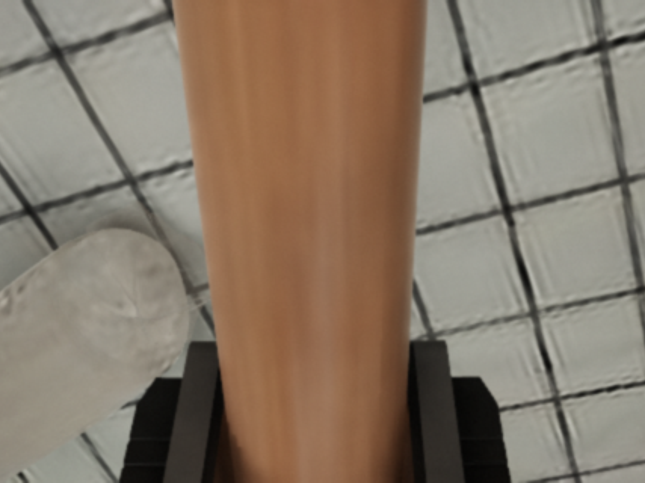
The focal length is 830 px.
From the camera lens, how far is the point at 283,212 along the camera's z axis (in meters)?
0.085

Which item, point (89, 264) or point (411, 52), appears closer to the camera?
point (411, 52)

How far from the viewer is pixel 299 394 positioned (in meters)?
0.101

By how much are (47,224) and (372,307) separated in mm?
215

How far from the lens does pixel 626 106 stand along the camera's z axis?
0.818ft

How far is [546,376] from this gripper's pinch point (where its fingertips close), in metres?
0.209

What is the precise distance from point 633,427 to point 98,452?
0.224 m

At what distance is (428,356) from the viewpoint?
123mm

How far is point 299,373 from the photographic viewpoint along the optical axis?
99 millimetres

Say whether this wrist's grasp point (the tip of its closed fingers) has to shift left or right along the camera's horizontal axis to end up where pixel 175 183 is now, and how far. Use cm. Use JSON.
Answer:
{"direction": "left", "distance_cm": 4.8}

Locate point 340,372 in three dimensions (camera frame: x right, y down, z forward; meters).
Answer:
(0.002, 0.016, 0.099)

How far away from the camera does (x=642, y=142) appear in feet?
0.841

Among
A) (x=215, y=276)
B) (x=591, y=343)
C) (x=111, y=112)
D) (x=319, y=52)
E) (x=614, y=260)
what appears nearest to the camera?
(x=319, y=52)

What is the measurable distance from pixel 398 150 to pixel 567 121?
18.3cm

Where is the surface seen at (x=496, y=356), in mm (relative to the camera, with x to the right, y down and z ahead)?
(66, 44, 313)

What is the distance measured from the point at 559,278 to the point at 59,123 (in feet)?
0.576

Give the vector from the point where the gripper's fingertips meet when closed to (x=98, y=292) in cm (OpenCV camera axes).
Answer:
(-7.2, -1.0, 13.9)

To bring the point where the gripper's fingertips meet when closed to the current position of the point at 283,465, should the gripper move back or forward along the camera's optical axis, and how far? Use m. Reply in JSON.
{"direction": "back", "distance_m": 0.020}

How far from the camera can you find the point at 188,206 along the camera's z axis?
0.913 feet

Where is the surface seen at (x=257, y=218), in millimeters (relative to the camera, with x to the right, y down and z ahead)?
(-7, -2, 87)

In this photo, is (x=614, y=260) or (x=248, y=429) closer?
(x=248, y=429)

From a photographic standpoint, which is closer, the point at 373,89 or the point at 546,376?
the point at 373,89

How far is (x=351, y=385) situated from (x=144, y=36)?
171 millimetres

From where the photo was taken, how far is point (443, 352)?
0.404 feet

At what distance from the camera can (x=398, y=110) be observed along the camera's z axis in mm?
83

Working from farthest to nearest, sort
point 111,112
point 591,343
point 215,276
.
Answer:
1. point 591,343
2. point 111,112
3. point 215,276
